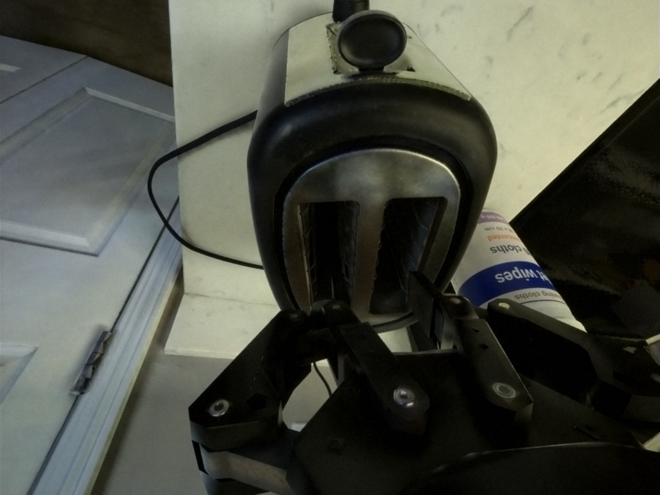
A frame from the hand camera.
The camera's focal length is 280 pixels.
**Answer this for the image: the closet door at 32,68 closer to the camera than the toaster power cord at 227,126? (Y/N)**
N

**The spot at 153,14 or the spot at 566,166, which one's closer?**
The spot at 566,166 is closer to the camera.

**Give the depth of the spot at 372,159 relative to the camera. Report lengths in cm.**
Depth: 14.3 cm.

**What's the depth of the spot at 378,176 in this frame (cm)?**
I'd estimate 15.1 cm.

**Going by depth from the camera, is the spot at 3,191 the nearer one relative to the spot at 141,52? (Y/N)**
Y

